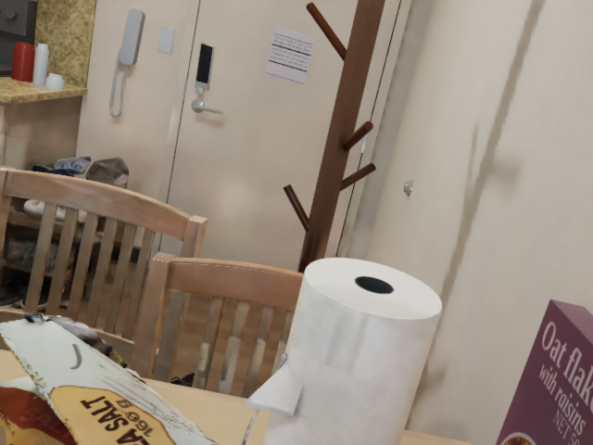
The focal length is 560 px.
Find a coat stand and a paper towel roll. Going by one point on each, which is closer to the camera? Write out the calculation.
Coat stand: pixel (337, 159), depth ≈ 125.5 cm
Paper towel roll: pixel (356, 305), depth ≈ 51.1 cm
Compare the depths: 51.1 < 125.5
Answer: paper towel roll
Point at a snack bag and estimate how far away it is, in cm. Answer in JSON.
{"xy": [52, 361], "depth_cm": 57.2}
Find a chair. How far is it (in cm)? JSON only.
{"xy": [158, 216], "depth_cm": 123.2}
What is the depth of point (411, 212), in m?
1.970
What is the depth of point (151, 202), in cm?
123.4
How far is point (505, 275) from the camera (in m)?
0.974
